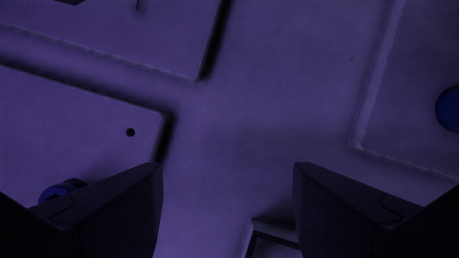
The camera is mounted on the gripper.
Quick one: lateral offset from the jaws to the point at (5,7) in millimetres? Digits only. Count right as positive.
-84
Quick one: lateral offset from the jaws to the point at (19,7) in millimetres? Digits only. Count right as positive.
-79
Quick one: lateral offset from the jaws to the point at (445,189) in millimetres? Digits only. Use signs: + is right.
86
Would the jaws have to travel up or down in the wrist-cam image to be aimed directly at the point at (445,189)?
down
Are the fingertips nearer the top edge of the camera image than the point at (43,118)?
no
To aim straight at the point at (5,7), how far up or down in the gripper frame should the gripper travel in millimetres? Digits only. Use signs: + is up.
41
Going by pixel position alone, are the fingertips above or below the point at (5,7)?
below
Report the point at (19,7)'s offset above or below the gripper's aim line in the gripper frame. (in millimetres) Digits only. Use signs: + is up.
41
